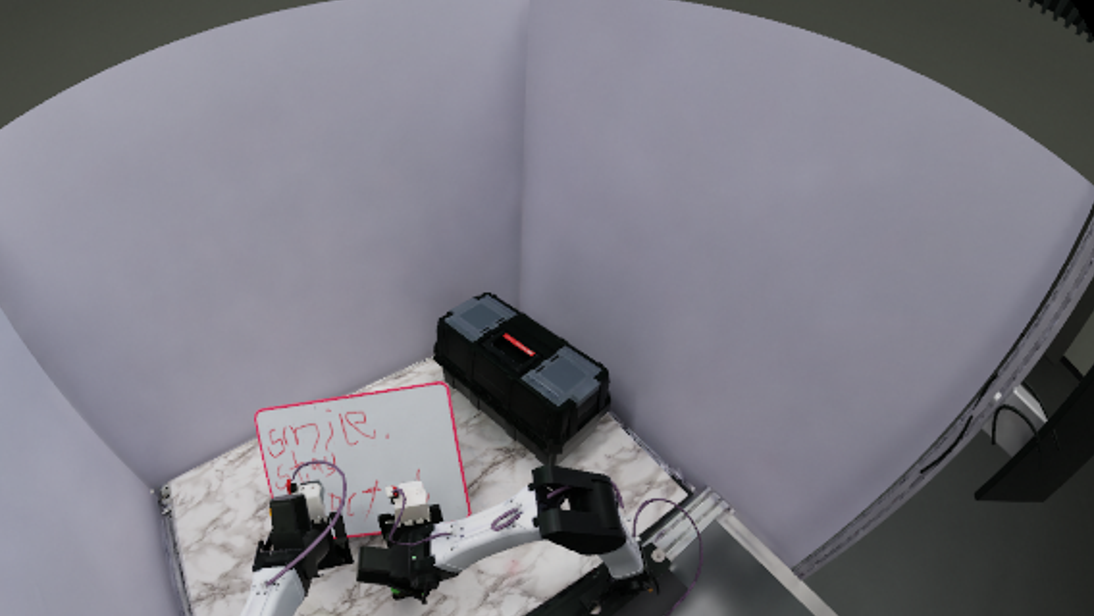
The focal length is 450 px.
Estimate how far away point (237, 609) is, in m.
0.727
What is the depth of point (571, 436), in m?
0.934
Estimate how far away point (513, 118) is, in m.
0.952
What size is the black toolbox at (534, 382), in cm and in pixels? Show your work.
Actual span ≈ 43.8 cm
Endpoints: (448, 311), (593, 431)
Span in the image = √((593 - 448)² + (431 - 311)²) = 188 px
